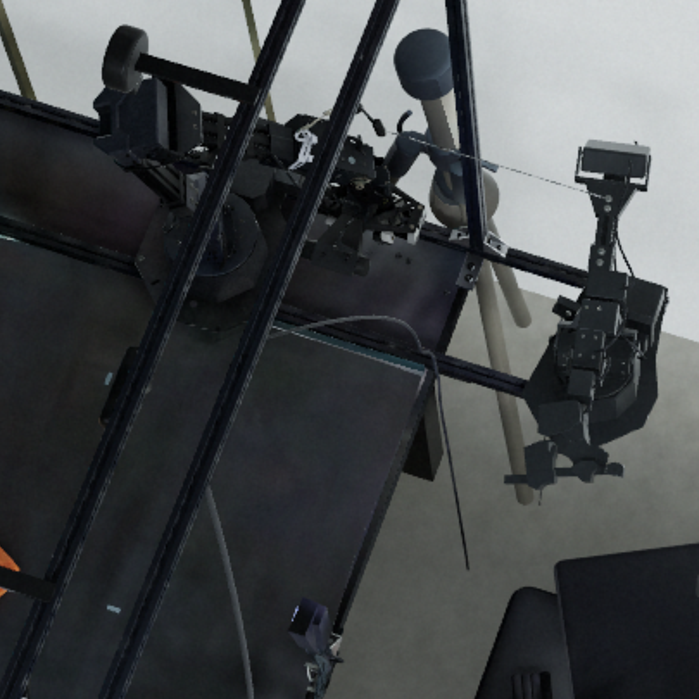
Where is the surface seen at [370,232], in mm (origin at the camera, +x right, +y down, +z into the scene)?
(28, -156, 4484)

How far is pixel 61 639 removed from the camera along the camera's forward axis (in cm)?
429.9

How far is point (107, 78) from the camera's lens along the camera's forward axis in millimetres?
3435

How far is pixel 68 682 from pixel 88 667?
32mm

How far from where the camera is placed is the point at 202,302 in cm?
443.4

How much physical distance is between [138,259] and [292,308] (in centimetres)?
21.6

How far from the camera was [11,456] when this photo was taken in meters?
4.399

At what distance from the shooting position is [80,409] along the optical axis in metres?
4.415

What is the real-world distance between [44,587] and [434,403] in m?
1.728

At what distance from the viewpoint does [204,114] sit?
4.103m

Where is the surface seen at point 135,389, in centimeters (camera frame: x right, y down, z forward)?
(-21.0, 3.9, 331.7)

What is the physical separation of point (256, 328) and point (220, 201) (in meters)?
0.144

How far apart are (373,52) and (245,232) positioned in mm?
972

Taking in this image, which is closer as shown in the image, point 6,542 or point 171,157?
point 171,157

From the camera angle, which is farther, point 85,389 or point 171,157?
point 85,389

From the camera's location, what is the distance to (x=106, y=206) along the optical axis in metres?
4.527

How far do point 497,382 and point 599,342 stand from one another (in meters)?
0.294

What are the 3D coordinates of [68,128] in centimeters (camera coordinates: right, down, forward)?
(-38.1, -30.0, 456.9)

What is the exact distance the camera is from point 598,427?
4328 mm

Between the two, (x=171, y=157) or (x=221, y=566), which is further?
(x=221, y=566)

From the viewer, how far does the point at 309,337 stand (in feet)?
14.537
